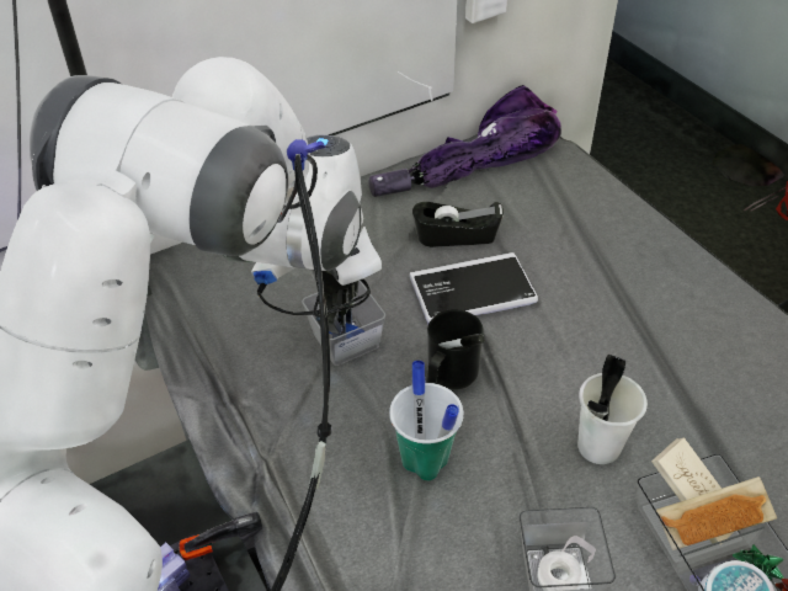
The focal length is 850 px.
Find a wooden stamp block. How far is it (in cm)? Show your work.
Position in the image: (707, 525)
Opposite edges: (709, 492), (723, 535)
Apparent size = sqrt((723 - 709)**2 + (535 - 492)**2) = 45 px
Physical size ~ 5.4 cm
Distance = focal length * physical size / apparent size = 850 * 5.4 / 45 = 102.0 cm
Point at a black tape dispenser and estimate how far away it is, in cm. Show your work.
Position in the image: (477, 227)
Opposite edges: (415, 224), (499, 224)
Apparent size = 499 - 415 = 84 px
Physical size ~ 14.9 cm
Distance = focal length * physical size / apparent size = 850 * 14.9 / 84 = 150.8 cm
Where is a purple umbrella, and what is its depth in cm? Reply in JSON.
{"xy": [526, 131], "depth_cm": 166.1}
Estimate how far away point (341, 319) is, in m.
1.29
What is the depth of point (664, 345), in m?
1.37
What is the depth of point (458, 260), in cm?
150.7
